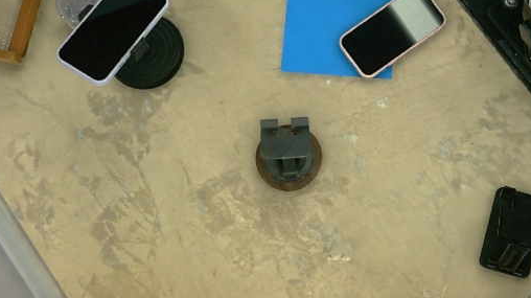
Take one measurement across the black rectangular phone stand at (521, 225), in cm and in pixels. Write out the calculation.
Actual size: about 11.5 cm
Opposite edges: (509, 274), (529, 194)
Size in pixels = sqrt((529 - 509)^2 + (274 - 194)^2) = 82 px
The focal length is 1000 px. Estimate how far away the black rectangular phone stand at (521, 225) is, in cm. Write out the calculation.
Distance = focal length * actual size / size in pixels = 1000 * 11.5 / 82 = 140.2 cm
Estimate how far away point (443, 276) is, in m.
1.393
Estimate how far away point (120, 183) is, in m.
1.436
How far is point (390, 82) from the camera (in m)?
1.453
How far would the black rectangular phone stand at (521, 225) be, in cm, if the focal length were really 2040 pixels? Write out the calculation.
Distance = focal length * actual size / size in pixels = 2040 * 11.5 / 82 = 286.1 cm
